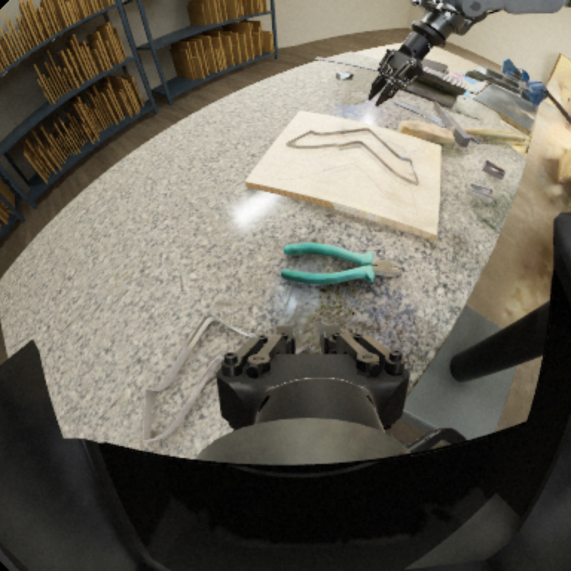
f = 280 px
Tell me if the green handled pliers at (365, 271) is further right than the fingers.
yes
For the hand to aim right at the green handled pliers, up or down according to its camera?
up
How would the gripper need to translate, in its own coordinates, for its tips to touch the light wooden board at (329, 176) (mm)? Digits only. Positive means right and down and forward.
45, -183, 246
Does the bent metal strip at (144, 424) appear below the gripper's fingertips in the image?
yes
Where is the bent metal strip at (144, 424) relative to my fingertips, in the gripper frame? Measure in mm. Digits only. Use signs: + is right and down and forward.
-198, 143, 18
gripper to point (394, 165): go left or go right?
right
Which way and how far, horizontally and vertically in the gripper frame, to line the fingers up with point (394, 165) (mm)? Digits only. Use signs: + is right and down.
170, -215
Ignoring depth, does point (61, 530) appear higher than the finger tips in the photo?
no
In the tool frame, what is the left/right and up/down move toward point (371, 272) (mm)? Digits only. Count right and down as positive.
89, -30
